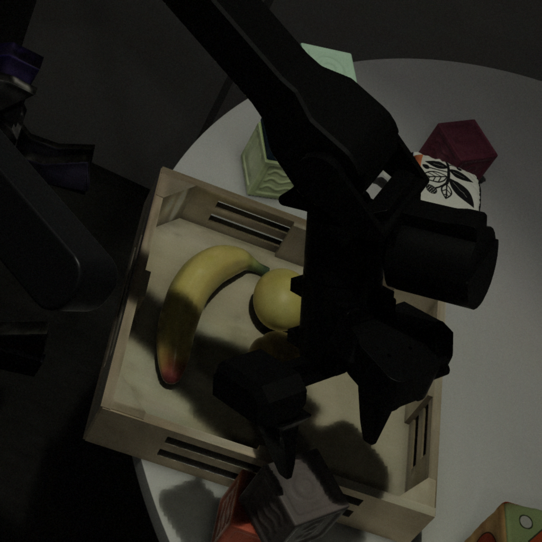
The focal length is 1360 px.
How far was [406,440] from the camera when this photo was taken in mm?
1236

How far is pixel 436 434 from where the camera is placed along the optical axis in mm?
1188

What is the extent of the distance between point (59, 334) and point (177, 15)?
3.994ft

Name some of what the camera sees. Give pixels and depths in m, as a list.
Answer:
- yellow banana (184, 309): 1.185 m

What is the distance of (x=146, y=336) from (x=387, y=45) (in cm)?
92.8

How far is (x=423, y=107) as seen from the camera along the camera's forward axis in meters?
1.54

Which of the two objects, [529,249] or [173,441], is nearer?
[173,441]

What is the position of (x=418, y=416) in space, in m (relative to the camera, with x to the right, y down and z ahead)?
(0.135, 0.133, 1.246)

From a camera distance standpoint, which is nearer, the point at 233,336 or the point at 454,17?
the point at 233,336

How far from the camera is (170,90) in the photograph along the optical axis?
2140mm

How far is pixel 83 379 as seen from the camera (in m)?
2.02

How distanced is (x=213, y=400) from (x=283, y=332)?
3.35 inches

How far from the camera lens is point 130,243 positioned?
221.2 cm

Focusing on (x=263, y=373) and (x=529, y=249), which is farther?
(x=529, y=249)

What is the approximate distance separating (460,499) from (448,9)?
911mm

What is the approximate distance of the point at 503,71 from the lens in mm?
1643

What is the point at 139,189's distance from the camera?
2.29 m

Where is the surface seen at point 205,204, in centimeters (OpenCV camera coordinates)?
(-6.1, -6.3, 127.6)
